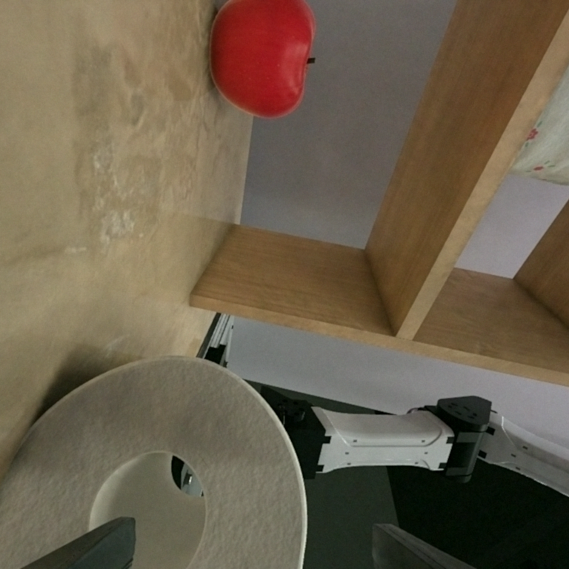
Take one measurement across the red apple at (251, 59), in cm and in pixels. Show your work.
True size ≈ 7.6 cm
Edges: (209, 59), (315, 59)
Size in pixels = 315 - 209 = 106 px
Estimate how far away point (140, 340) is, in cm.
19.8
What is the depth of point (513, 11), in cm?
20.5
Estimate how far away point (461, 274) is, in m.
0.423
